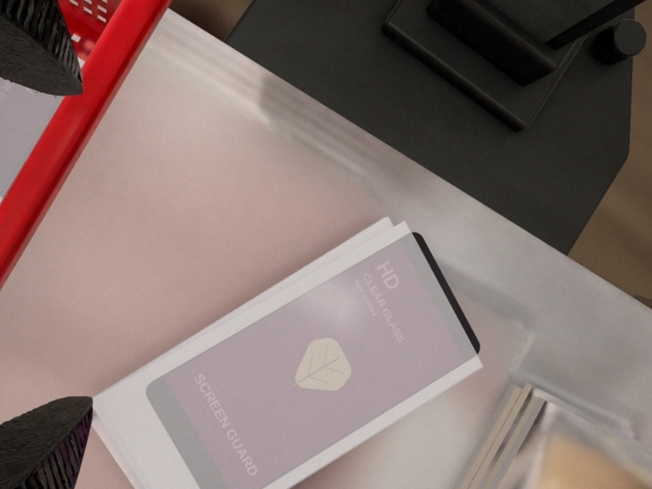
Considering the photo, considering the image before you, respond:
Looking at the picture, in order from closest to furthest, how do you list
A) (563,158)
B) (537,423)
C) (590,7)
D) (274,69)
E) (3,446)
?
(3,446)
(537,423)
(590,7)
(274,69)
(563,158)

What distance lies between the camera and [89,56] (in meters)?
0.208

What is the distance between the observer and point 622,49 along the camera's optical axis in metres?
0.811

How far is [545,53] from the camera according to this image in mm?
725

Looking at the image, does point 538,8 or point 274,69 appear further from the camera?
point 274,69

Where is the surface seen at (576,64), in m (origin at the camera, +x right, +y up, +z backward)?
(0.368, 0.265, -0.854)

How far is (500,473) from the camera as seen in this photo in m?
0.311

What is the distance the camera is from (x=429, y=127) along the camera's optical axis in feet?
2.670

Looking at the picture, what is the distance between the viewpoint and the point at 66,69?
0.154 metres

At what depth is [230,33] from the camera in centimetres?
76.4

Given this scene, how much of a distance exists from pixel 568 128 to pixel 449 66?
0.211 m

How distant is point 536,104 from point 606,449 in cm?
59.7

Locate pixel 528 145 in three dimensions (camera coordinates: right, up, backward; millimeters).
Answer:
(294, 144, -841)

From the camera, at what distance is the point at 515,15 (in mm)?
706

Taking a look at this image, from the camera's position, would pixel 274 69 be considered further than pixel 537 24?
Yes

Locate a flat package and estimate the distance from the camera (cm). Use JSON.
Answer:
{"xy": [312, 344], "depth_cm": 29.0}

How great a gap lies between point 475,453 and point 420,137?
54.6 cm

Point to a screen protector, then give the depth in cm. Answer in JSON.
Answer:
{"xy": [426, 253], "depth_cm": 30.2}

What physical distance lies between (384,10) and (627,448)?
2.152 ft
